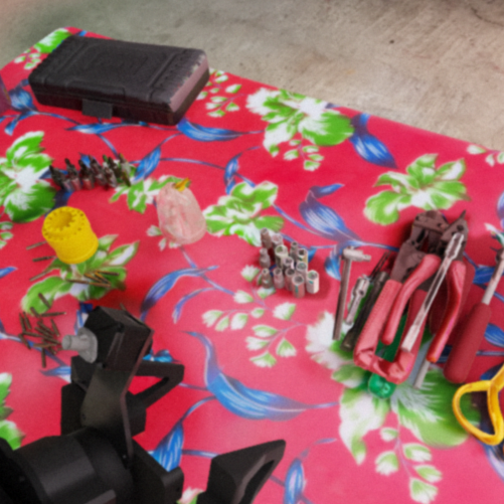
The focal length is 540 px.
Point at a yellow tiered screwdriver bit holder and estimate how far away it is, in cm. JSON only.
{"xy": [70, 226], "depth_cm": 58.8}
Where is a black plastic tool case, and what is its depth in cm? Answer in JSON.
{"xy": [144, 82], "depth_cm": 74.2}
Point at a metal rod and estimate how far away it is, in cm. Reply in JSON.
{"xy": [358, 295], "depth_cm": 53.9}
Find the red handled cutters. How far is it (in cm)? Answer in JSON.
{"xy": [423, 272], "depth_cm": 50.3}
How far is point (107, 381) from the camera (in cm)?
28.8
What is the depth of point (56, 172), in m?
0.684
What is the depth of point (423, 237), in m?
0.556
